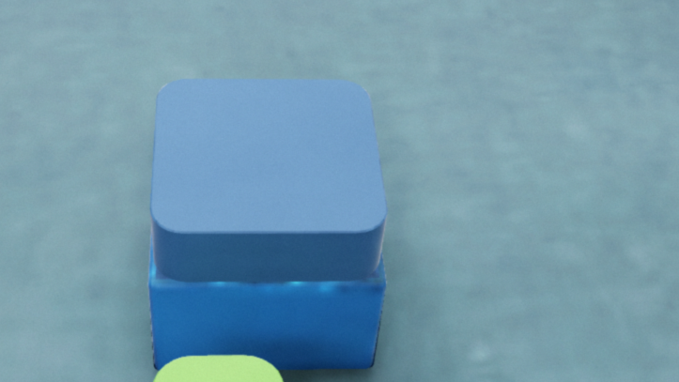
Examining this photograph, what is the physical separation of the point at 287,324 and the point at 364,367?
31mm

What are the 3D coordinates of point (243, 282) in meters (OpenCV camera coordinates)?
(-0.025, 0.024, 0.272)

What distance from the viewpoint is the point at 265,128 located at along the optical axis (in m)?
0.287

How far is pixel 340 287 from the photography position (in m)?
0.275

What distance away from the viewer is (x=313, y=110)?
294 millimetres

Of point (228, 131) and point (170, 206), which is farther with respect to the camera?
point (228, 131)

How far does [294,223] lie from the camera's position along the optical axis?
262 millimetres

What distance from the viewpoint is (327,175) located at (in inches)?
10.86

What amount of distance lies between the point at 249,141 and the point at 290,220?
0.101 feet

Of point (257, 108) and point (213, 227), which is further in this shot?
point (257, 108)

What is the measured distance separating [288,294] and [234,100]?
58 mm

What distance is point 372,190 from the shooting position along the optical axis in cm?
27.3

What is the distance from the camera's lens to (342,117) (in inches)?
11.51

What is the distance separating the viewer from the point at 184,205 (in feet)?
0.866

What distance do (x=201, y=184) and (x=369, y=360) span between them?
73 mm

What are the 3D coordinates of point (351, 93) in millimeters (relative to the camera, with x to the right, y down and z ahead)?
(3, -28, 300)
